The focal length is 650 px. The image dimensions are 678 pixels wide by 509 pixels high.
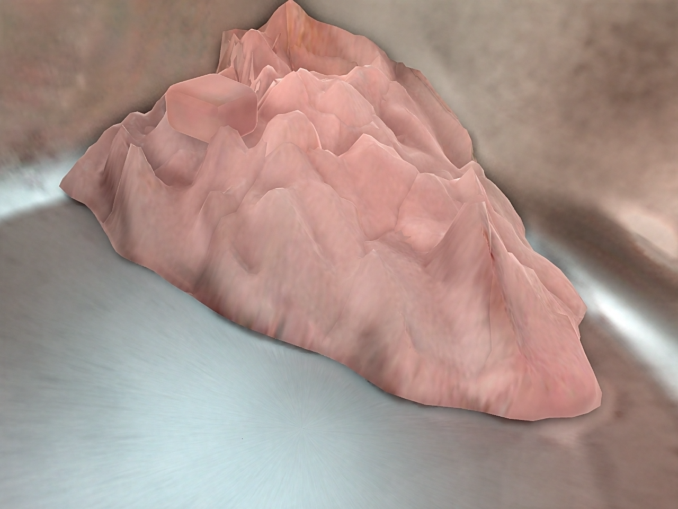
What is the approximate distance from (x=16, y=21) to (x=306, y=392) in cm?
10.9

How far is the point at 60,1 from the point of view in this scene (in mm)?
155

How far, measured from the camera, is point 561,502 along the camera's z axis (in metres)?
0.110

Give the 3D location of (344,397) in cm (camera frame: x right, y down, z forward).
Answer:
(0.1, 2.6, 11.8)

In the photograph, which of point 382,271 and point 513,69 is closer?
point 382,271

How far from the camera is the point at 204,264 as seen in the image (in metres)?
0.131

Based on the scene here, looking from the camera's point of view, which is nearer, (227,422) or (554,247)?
(227,422)

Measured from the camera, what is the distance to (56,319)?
0.388 feet

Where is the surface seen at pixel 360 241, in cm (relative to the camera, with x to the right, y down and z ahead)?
(0.4, -0.3, 12.9)

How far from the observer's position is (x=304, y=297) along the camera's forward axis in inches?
4.89

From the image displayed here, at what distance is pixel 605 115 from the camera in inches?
6.72

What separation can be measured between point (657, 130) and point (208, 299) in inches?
4.69

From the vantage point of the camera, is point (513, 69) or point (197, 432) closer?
point (197, 432)

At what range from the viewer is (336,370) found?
0.123 metres

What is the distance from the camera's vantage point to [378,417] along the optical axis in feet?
0.382

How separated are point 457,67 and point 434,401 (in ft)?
0.334

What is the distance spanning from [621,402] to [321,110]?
3.55 inches
